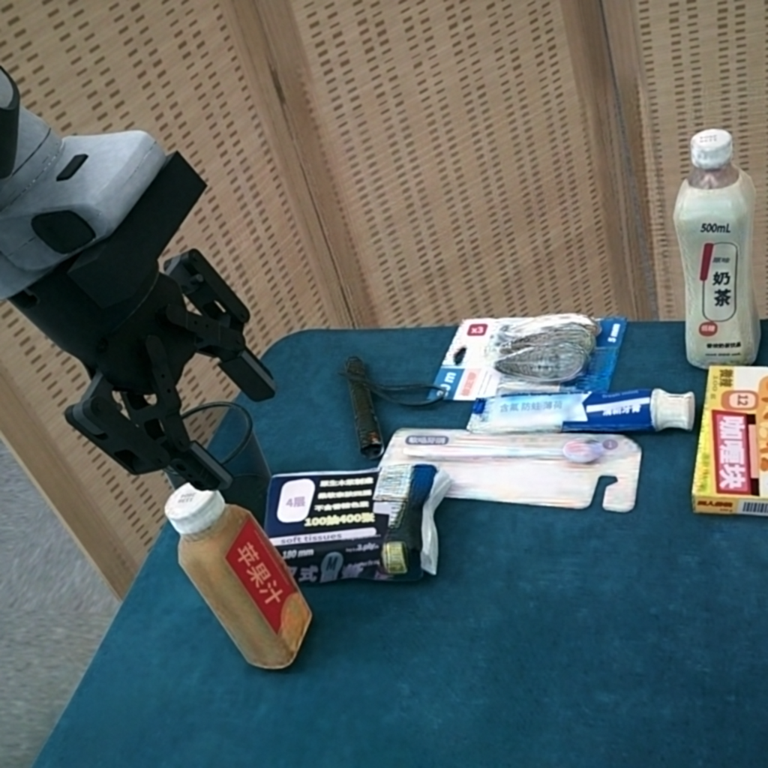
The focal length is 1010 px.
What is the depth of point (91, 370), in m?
0.566
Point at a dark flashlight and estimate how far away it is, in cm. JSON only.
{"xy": [371, 440], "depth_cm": 93.4}
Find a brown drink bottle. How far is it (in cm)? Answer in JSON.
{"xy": [254, 605], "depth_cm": 75.5}
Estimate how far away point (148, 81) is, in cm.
106.6
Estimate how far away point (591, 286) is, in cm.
170.5
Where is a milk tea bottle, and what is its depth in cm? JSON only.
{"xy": [700, 225], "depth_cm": 81.6}
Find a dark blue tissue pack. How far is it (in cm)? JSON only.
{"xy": [329, 546], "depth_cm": 81.9}
